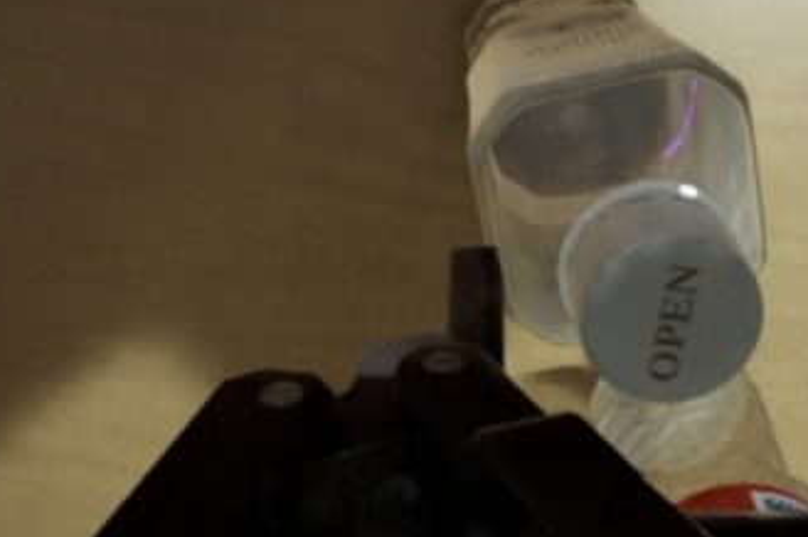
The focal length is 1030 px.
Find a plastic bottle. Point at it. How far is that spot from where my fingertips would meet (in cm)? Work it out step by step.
Where the fingertips would meet: pixel (667, 289), depth ≈ 17.4 cm
Plastic bottle: pixel (543, 117), depth ≈ 20.2 cm
Forward = object depth − fingertip depth = 20.2 − 17.4 = 2.8 cm
Right of the fingertips ≈ -2.0 cm
Down from the fingertips ≈ -3.2 cm
Total distance = √(forward² + right² + down²) = √(2.8² + (-2.0)² + (-3.2)²) = 4.7 cm
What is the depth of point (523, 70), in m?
0.23
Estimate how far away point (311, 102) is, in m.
0.37
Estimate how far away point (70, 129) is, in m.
0.37
